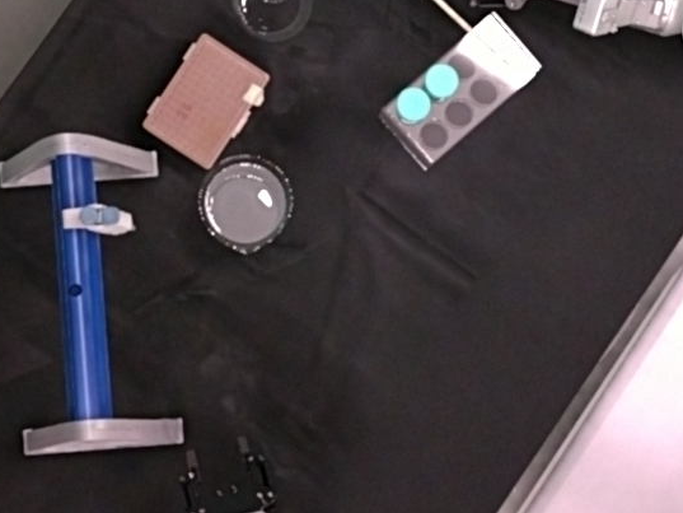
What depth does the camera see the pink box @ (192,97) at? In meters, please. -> Roughly 3.23 m.
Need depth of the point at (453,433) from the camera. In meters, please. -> Maybe 3.27 m.
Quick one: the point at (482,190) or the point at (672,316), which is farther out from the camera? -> The point at (672,316) is the farther one.
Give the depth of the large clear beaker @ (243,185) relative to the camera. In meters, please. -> Maybe 3.20 m.
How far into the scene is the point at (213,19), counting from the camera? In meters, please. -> I'd say 3.29 m.
